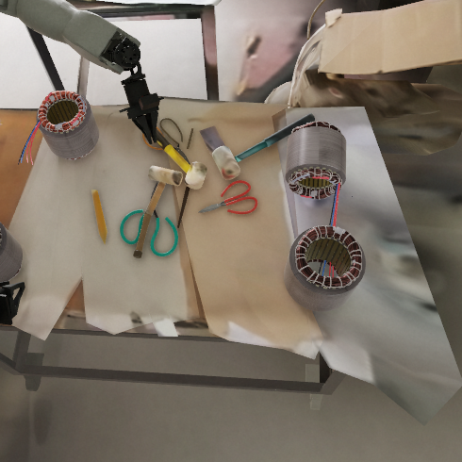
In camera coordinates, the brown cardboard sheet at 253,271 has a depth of 1.48 m.
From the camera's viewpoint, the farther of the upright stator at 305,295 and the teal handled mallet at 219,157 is the teal handled mallet.
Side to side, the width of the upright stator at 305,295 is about 0.16 m.
